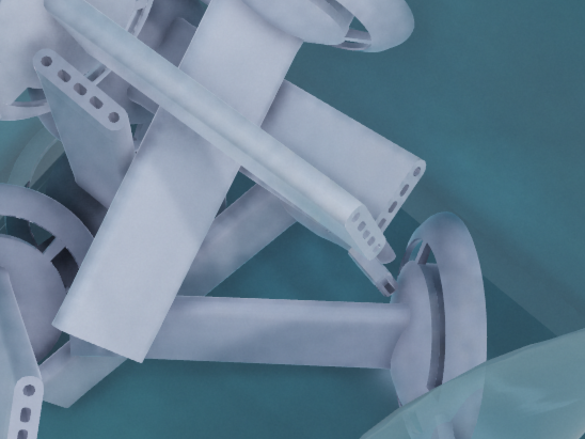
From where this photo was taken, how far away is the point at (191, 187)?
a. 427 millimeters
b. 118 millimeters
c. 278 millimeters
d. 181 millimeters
a. 427 millimeters
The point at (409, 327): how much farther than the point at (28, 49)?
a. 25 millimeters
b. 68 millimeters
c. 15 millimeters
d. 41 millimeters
b. 68 millimeters
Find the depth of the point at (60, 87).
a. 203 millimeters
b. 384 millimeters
b. 384 millimeters
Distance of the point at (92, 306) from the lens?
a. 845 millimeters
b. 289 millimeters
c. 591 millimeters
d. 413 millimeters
d. 413 millimeters
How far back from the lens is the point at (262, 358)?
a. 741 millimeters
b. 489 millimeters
b. 489 millimeters
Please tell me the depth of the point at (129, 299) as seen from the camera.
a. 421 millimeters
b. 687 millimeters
a. 421 millimeters
